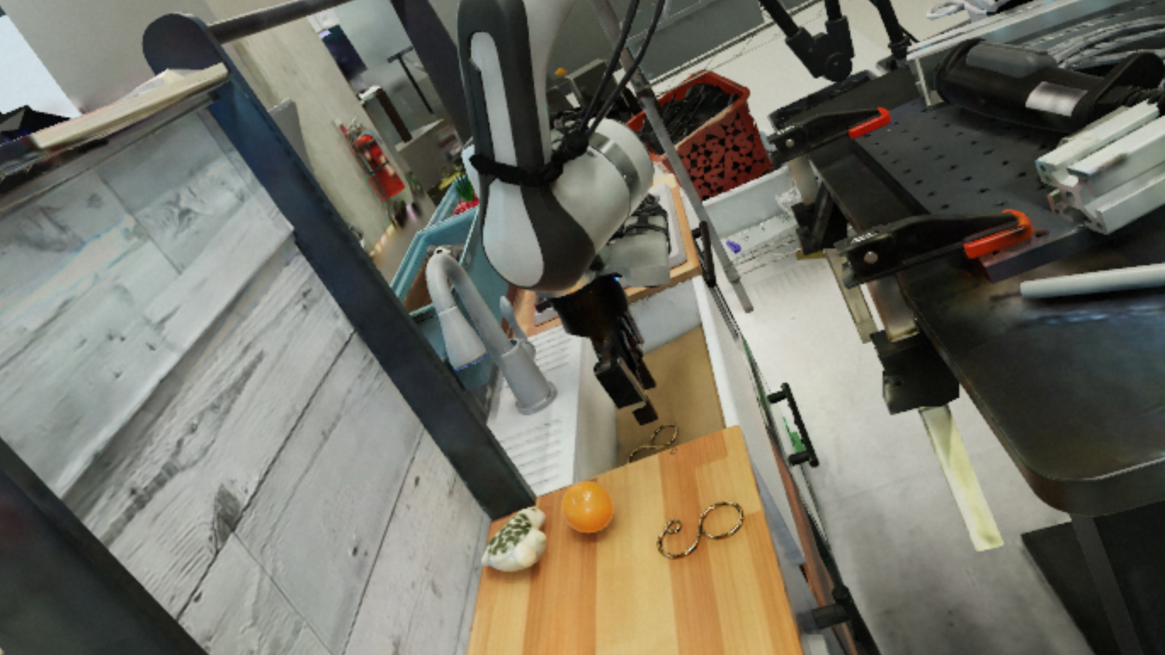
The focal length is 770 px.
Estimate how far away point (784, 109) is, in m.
2.15
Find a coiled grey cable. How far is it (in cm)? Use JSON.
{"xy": [1160, 21], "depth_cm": 55.2}
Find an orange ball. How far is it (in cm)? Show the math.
Position in the image: (592, 511)
Edge pixels: (561, 506), (613, 506)
Span in pixels = 613 − 561 = 52 px
Physical span ≈ 4.2 cm
Distance from the camera = focal length × physical span ÷ span in pixels = 770 × 4.2 ÷ 52 = 62.2 cm
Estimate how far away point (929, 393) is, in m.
0.50
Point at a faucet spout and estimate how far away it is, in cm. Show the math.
Position in the image: (441, 271)
Edge pixels: (432, 255), (484, 358)
Span in pixels = √((484 − 432)² + (358 − 255)²) = 115 px
Physical span ≈ 11.8 cm
Distance from the camera = focal length × physical span ÷ span in pixels = 770 × 11.8 ÷ 115 = 79.0 cm
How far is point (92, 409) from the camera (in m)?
0.39
